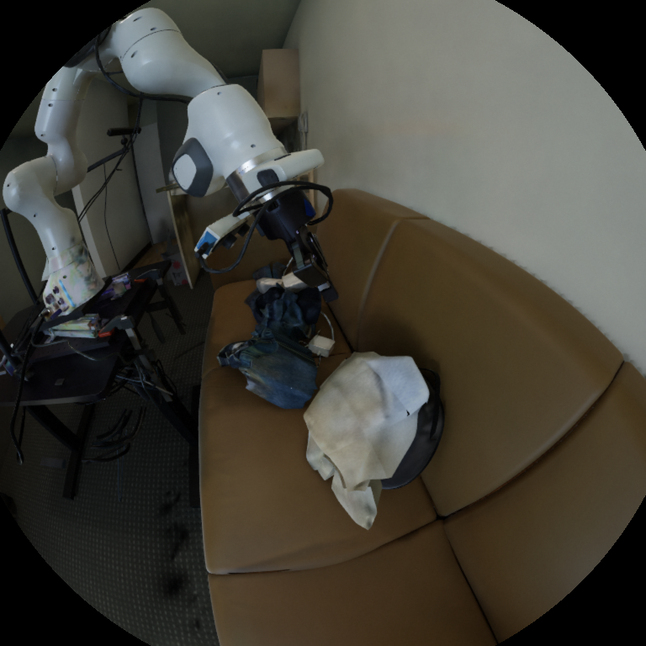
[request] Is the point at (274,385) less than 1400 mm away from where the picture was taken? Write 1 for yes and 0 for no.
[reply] 1
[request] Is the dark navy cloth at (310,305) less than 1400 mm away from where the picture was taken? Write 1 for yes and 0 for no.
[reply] 1
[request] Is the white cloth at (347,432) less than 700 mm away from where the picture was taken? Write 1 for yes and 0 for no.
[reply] 1
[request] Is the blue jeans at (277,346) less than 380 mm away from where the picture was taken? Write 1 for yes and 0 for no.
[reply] 0
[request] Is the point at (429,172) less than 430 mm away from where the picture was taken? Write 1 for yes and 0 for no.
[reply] 0
